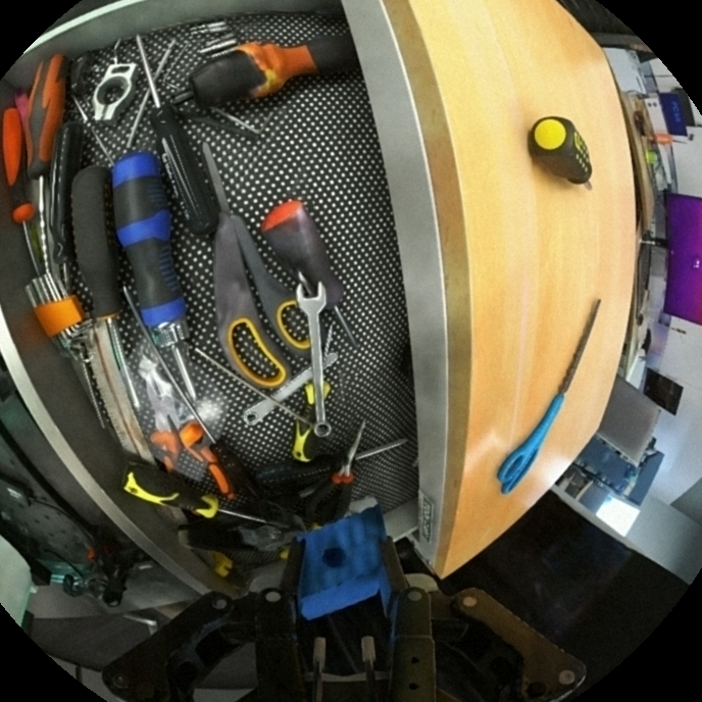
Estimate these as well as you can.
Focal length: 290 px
The camera depth at the spot at pixel <247, 488> is 0.245 m.
For the spot at pixel <451, 477> versus the spot at pixel <173, 134>, the deeper object is the spot at pixel <451, 477>.
The distance between the lens and the chromed spanner seen at <316, 306> is 0.207 m.
Measured from the camera, the spot at pixel <47, 246> is 0.115 m away.
The vector from the spot at pixel <197, 271> to the screwdriver seen at <293, 246> has a length of 0.073 m.
